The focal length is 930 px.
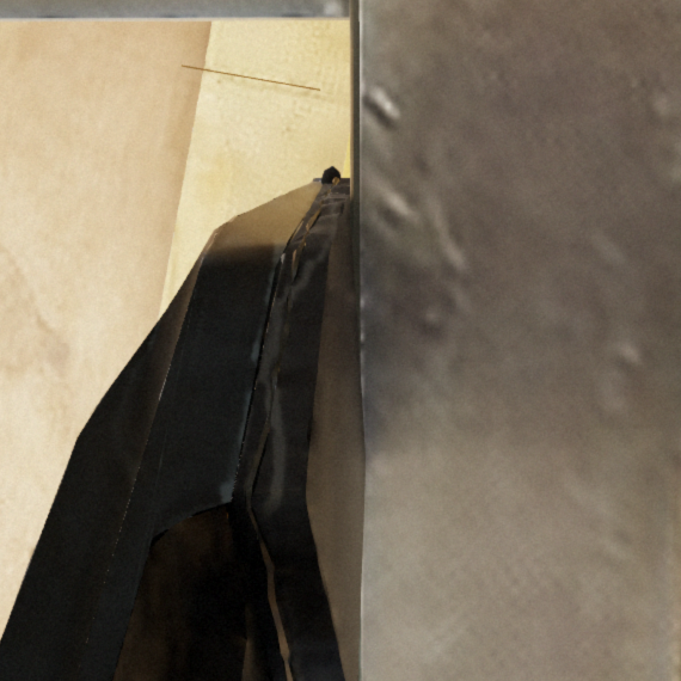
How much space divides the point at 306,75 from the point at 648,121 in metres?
0.09

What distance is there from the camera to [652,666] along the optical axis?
0.311 ft

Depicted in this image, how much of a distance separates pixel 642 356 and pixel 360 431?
0.03m

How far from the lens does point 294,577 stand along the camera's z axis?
6.3 centimetres

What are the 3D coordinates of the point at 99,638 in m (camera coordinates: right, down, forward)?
(-0.012, 0.015, 0.052)

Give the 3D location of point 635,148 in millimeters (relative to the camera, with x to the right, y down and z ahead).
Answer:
(29, -19, 89)

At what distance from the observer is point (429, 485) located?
0.309ft

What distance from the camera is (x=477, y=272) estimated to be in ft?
0.30

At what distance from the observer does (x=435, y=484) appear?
94 millimetres

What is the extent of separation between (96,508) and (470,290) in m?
0.04

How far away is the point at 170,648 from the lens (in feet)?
0.19

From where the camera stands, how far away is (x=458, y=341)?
9.2cm

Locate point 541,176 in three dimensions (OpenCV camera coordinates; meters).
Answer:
(0.020, -0.016, 0.090)

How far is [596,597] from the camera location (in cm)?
9.4

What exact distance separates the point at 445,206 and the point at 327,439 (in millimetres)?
32

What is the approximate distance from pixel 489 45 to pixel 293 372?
43mm

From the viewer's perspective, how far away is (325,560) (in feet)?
0.21
